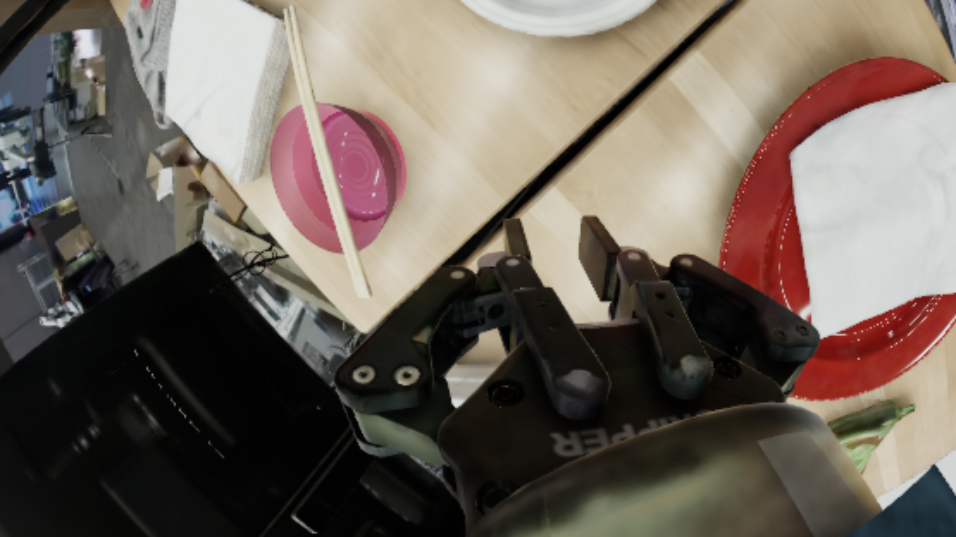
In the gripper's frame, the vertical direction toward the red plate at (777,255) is down.
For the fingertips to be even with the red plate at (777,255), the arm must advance 2.5 cm.
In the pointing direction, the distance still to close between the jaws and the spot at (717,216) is 4.8 cm.
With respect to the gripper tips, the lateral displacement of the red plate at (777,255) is 17.3 cm to the right.
